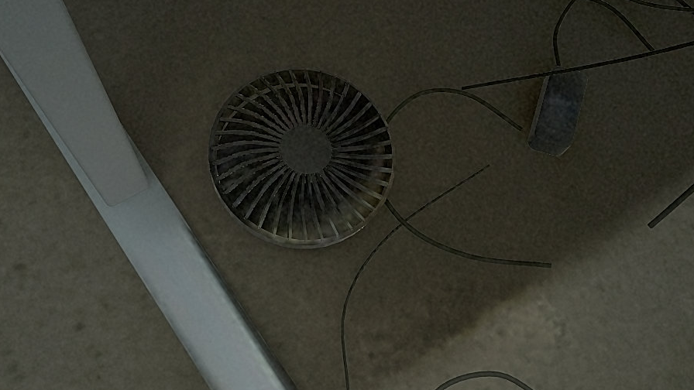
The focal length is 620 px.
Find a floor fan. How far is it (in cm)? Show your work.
Position in the image: (321, 145)
Endpoints: (208, 157), (395, 157)
Size in pixels = 395 - 208 = 187 px
True size ≈ 20.7 cm
Depth = focal length * true size / size in pixels = 620 * 20.7 / 187 = 68.6 cm
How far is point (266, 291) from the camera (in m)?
0.699
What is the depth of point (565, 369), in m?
0.713
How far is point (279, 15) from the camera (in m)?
0.837
